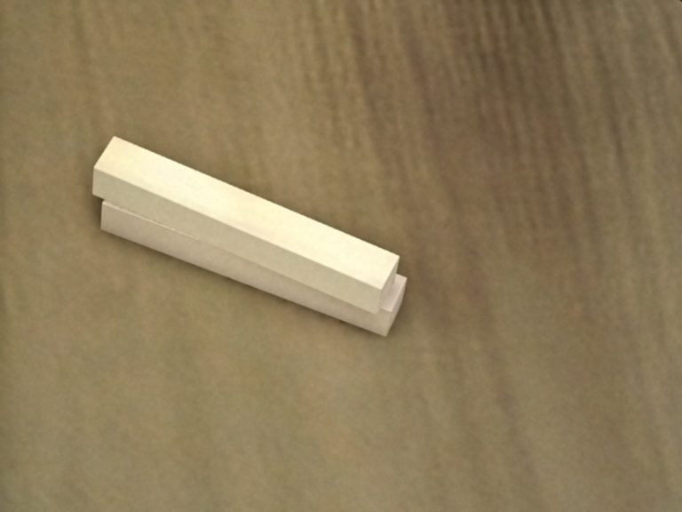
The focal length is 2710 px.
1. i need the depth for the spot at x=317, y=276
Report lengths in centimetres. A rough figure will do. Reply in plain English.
I'd estimate 59 centimetres.
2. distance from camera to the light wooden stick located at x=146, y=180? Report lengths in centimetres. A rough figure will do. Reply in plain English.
Around 59 centimetres.
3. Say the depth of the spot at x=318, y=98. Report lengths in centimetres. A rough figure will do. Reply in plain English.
About 64 centimetres from the camera.
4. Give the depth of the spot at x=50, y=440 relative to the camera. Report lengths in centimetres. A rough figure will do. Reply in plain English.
Close to 57 centimetres.
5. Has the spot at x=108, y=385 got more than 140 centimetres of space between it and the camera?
No.
